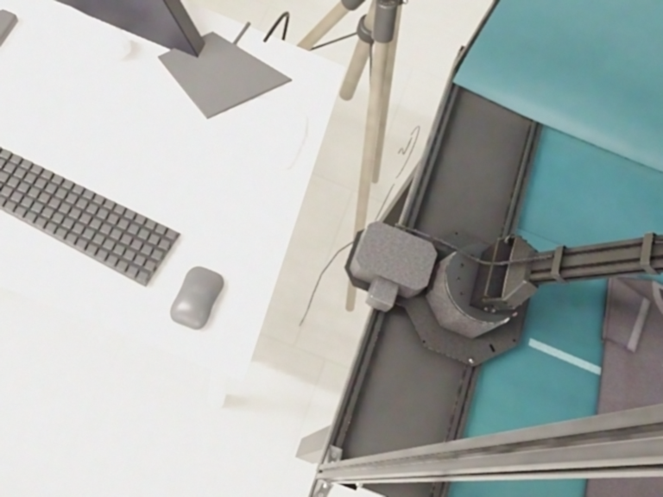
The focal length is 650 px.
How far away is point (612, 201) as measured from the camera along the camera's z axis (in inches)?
46.13

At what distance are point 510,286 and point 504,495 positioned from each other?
326 millimetres

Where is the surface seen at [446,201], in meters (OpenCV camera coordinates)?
(0.197, -0.080, 1.108)

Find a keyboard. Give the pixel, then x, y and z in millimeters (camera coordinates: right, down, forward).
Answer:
(25, 183), at (-461, -98, 979)

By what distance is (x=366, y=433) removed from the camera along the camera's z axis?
949 mm

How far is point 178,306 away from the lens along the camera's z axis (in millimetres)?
949

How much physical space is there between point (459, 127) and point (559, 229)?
25.1 cm

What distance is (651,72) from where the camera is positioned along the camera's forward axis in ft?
3.407

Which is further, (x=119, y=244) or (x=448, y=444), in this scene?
(x=119, y=244)

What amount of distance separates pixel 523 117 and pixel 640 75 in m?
0.210

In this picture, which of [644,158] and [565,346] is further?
[644,158]

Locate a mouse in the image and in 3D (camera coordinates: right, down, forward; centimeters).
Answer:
(193, 315), at (-20.1, 9.8, 94.8)

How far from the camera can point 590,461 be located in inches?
10.57

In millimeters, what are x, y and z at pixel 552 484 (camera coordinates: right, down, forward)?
(331, 354, 975)

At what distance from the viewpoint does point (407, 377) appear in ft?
3.246

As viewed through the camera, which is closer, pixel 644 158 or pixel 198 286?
pixel 198 286

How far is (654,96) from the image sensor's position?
1080 mm

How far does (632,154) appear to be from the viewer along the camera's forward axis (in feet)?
3.899

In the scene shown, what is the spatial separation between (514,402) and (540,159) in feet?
1.456
